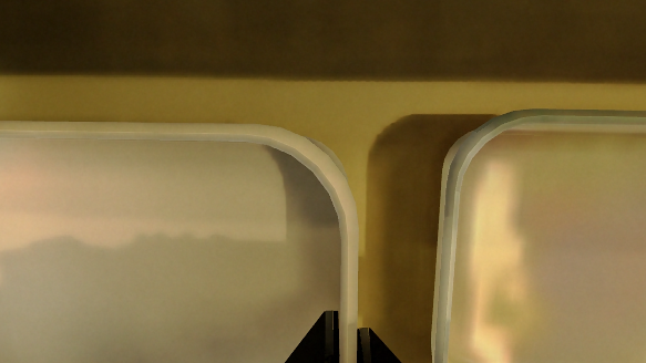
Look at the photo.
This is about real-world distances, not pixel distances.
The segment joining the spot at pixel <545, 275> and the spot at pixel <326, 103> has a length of 14.6 cm.
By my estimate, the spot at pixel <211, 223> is 18.5 cm from the camera.
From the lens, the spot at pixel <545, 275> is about 20.7 cm away.
